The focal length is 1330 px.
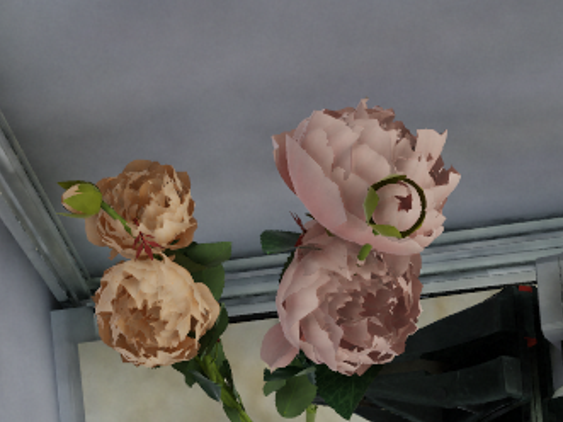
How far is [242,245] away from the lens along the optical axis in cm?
126.2

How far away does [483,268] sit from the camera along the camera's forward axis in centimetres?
126.2

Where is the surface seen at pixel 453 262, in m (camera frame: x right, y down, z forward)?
(0.161, 0.049, 1.255)

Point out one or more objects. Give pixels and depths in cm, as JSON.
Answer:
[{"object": "pink peony spray", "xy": [378, 179], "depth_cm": 52.5}, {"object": "peach flower", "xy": [169, 293], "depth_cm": 82.3}]

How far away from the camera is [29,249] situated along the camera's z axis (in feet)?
3.491

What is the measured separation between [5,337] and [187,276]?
211 millimetres

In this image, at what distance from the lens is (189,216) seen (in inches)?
33.41

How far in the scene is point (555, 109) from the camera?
1010 millimetres

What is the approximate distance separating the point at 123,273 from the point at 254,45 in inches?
6.42

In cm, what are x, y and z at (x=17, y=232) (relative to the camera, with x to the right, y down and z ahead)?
(-20.3, 1.6, 101.5)

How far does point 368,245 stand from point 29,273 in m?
0.655

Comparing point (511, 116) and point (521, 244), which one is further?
point (521, 244)

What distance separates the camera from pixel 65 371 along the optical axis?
3.990 ft

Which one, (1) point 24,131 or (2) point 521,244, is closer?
(1) point 24,131

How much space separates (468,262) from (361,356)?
71.0cm

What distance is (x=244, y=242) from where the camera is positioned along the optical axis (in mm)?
1251

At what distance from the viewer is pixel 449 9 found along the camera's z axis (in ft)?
2.644
